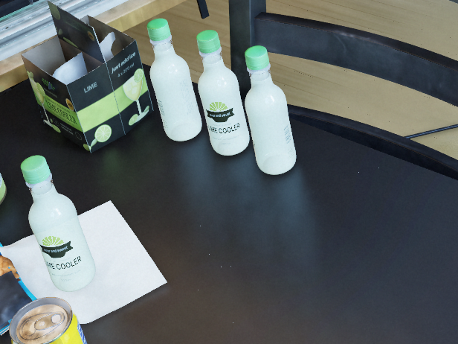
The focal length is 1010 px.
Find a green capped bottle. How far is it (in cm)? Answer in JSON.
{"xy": [276, 141], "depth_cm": 116.4}
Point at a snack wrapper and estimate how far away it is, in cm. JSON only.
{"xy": [11, 290], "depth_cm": 107.6}
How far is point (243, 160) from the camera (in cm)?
122.7
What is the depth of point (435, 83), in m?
1.183
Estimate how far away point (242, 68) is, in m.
1.331
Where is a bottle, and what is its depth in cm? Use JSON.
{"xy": [47, 219], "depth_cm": 102.0}
